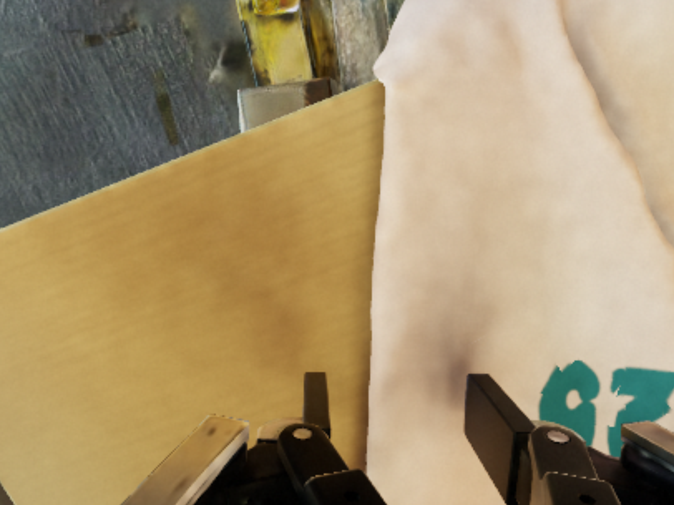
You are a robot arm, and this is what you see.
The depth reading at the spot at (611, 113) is 16 centimeters.
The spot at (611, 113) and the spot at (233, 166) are 12 centimeters apart.
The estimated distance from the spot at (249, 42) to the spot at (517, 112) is 43 centimeters.
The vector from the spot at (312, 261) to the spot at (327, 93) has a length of 33 centimeters.
